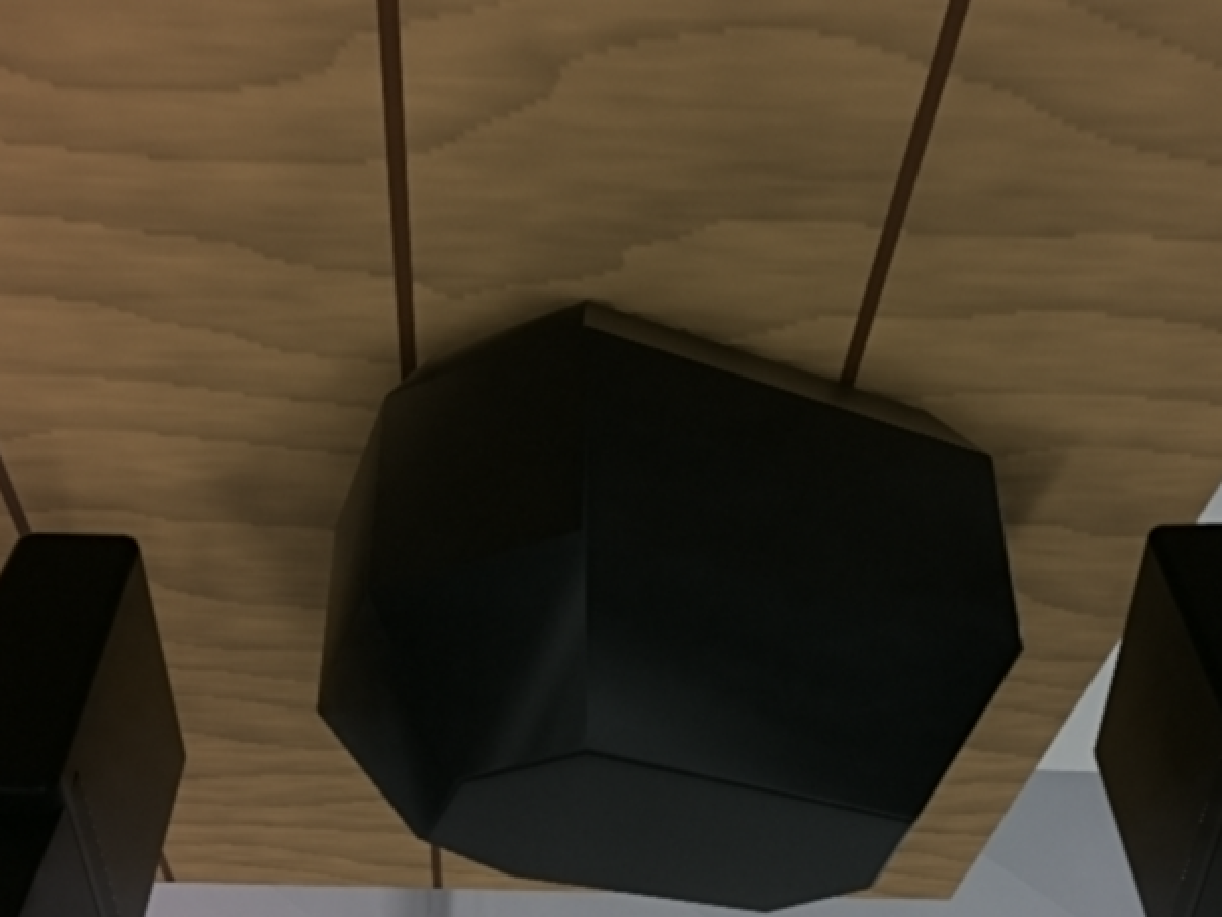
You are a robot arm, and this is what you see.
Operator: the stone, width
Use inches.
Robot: Approximately 1.5 inches
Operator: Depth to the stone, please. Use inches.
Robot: Approximately 3.2 inches
